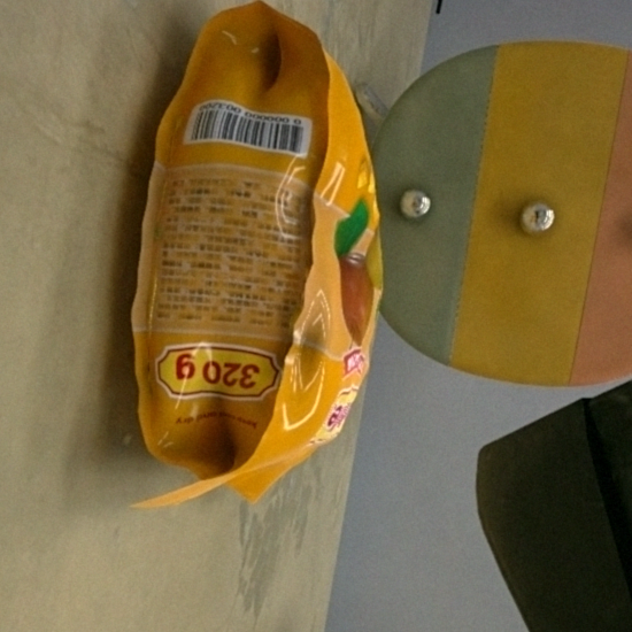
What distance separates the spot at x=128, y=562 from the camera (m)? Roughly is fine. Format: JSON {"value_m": 0.22}
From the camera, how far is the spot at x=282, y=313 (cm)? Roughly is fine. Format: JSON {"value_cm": 18}
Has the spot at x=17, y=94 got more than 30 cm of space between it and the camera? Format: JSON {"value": false}
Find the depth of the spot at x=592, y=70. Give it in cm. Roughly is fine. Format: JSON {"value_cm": 37}
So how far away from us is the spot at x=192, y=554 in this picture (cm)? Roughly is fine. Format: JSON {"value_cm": 28}
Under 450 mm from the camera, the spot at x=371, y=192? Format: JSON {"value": true}
